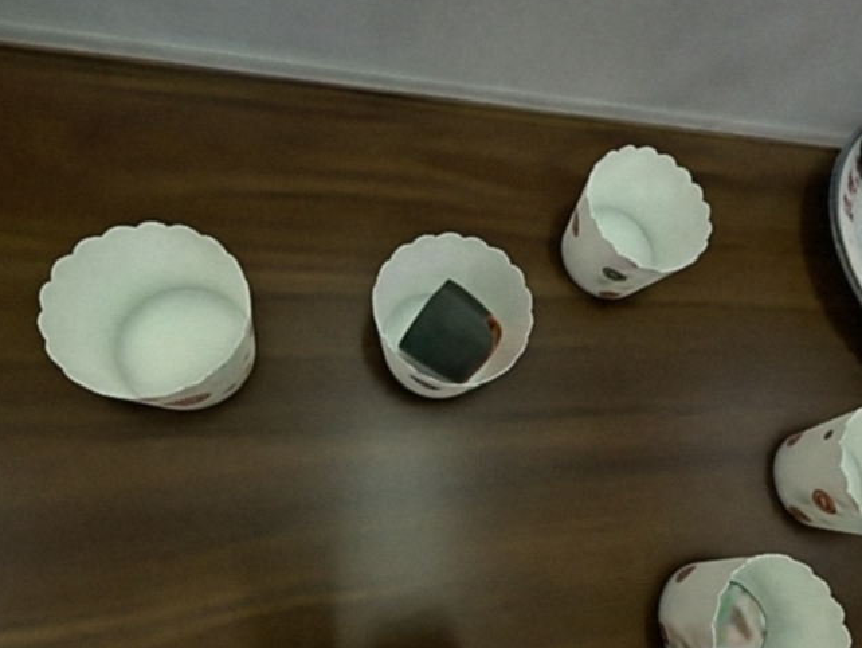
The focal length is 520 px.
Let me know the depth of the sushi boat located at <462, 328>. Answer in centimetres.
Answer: 18.1
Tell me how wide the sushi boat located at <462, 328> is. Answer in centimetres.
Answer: 2.9
